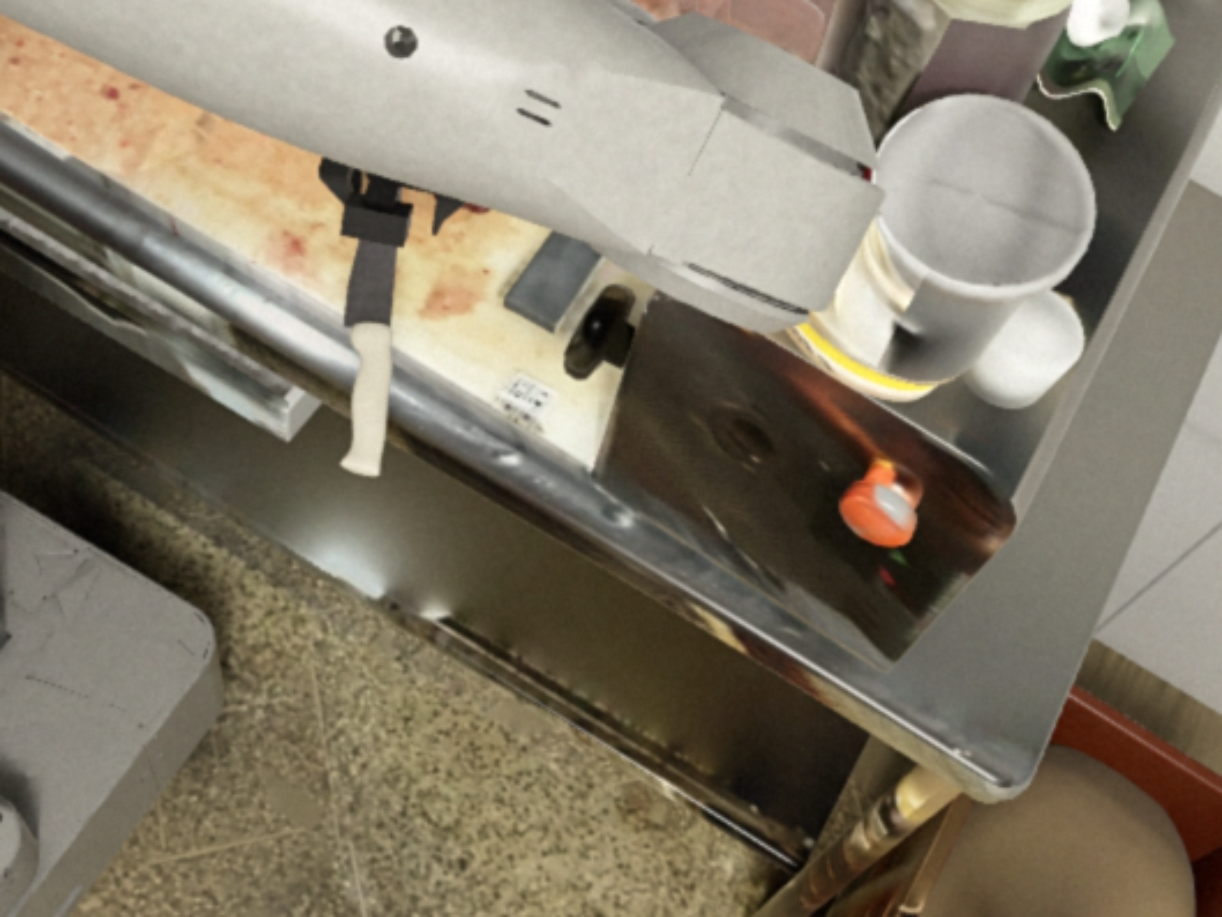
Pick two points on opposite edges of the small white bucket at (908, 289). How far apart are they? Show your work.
True span ≈ 15.9 cm
Edge pixels: (845, 335), (1054, 127)
Span in the image = √((1054 − 845)² + (335 − 127)²) = 295 px
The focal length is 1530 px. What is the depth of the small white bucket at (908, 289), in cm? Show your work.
Distance = focal length × true span ÷ span in the image = 1530 × 15.9 ÷ 295 = 82.5 cm
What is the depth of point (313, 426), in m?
1.859
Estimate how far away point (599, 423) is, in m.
1.187
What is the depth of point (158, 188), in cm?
121.6
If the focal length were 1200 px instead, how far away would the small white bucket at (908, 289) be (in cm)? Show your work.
Distance = focal length × true span ÷ span in the image = 1200 × 15.9 ÷ 295 = 64.7 cm
